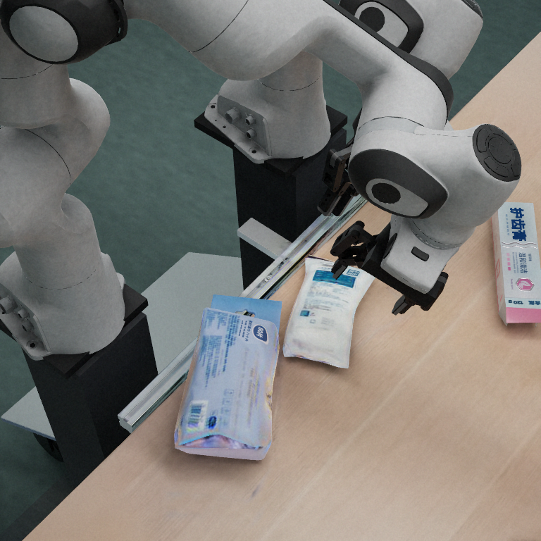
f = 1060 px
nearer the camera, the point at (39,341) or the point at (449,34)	The point at (449,34)
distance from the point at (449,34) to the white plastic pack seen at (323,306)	0.43 m
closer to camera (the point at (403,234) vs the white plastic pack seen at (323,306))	The point at (403,234)
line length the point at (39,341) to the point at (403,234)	0.60 m
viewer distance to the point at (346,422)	1.47 m
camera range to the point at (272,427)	1.47 m
